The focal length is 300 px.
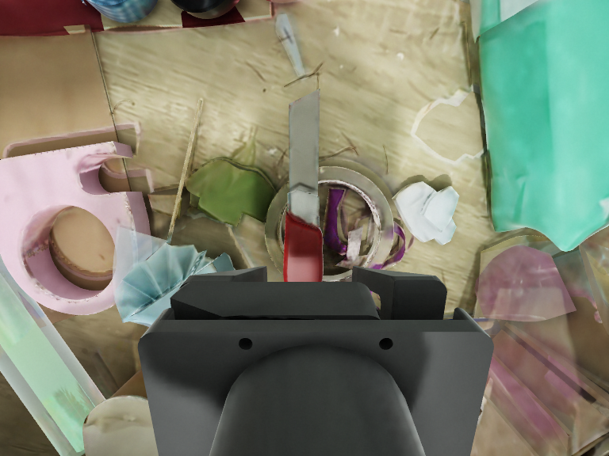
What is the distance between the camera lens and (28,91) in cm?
22.1

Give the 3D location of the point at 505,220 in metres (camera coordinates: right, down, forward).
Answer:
(0.140, -0.005, 0.210)

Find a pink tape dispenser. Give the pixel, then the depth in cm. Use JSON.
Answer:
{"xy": [44, 198], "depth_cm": 20.6}

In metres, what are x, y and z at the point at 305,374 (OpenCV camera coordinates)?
(0.000, 0.037, 0.075)

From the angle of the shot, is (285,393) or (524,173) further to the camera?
(524,173)

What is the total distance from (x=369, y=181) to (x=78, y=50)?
23.3 centimetres

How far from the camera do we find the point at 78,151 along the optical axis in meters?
0.20

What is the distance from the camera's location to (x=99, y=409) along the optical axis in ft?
0.63

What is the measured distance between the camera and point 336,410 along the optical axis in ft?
0.21

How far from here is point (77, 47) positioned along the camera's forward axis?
0.22m

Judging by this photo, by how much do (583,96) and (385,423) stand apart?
17.7cm

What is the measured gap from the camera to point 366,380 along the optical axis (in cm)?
7.7

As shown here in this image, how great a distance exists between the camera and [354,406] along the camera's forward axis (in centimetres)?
6.8

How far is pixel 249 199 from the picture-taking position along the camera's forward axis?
0.746ft

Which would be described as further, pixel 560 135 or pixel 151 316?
pixel 151 316

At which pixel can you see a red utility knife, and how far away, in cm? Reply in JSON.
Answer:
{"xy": [305, 254], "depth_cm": 20.2}

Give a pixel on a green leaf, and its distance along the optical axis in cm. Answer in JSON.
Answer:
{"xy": [216, 188], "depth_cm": 22.2}

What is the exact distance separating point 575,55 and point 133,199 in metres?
0.27

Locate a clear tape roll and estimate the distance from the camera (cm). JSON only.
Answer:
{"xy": [381, 247], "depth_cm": 22.6}

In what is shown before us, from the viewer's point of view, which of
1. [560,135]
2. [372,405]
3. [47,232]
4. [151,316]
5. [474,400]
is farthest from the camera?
[47,232]

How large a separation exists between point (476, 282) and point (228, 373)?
0.22 m
